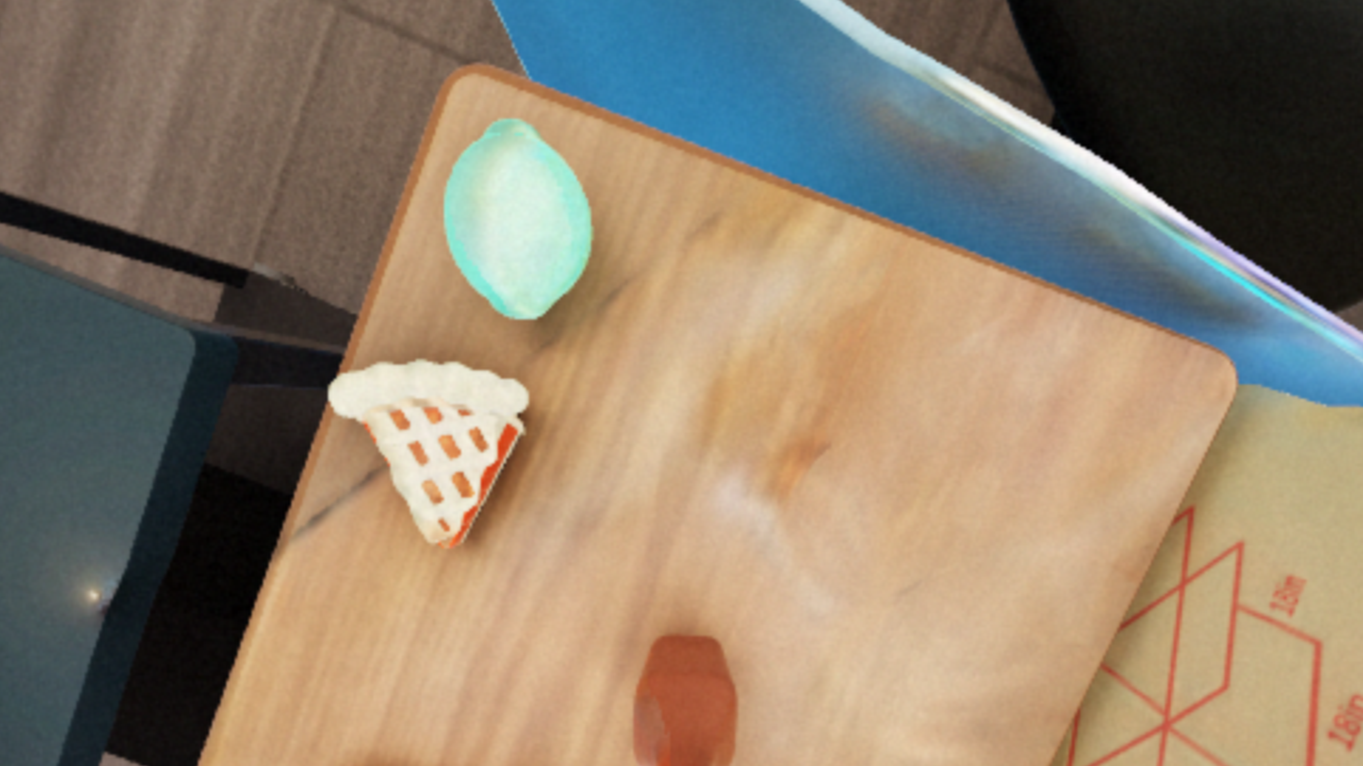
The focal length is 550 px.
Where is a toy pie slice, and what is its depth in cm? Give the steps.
Position in the image: (453, 419)
Edge pixels: (390, 466), (513, 379)
Size in the image = sqrt((513 - 390)^2 + (466 - 379)^2) = 151 px
True size ≈ 5.6 cm
Distance = focal length * true size / size in the image = 550 * 5.6 / 151 = 20.4 cm
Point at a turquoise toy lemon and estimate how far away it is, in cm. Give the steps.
Position in the image: (533, 204)
Edge pixels: (464, 272), (569, 167)
Size in the image = sqrt((569 - 464)^2 + (272 - 167)^2) = 148 px
True size ≈ 4.7 cm
Distance = focal length * true size / size in the image = 550 * 4.7 / 148 = 17.5 cm
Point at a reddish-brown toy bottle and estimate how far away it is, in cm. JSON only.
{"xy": [702, 719], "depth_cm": 17.3}
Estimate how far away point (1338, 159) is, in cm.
43.9
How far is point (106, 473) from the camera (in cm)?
21.6
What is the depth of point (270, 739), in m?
0.229
